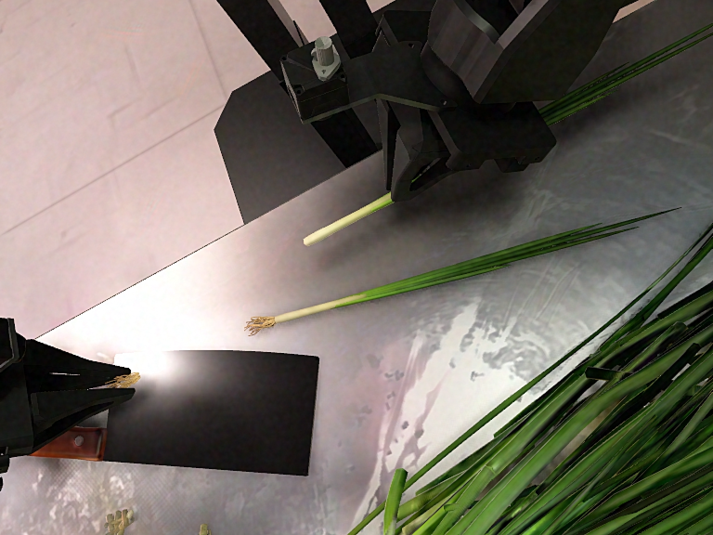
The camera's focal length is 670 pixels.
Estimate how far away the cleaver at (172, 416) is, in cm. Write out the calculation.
Physical size ~ 8.9 cm
Endpoints: (169, 466), (177, 350)
Size in the image = sqrt((177 - 169)**2 + (466 - 350)**2) = 116 px
Depth = focal length * physical size / size in the image = 670 * 8.9 / 116 = 51.4 cm
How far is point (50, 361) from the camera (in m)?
0.45
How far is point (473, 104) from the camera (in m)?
0.34
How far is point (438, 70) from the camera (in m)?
0.33
